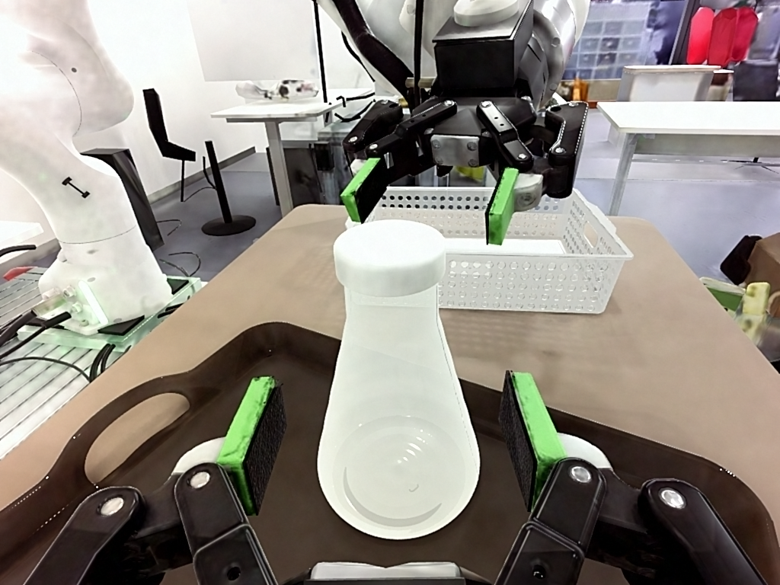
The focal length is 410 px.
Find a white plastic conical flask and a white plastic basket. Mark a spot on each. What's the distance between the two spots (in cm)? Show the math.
White plastic conical flask: at (410, 487), depth: about 21.9 cm
White plastic basket: at (471, 270), depth: about 42.1 cm
Offset across the image: about 14.6 cm
Depth offset = 42.1 - 21.9 = 20.2 cm
Distance = sqrt(offset across the image^2 + depth offset^2) = sqrt(14.6^2 + 20.2^2) = 24.9 cm
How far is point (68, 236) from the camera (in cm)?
60.8
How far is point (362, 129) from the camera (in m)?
0.274
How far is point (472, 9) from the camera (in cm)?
24.9
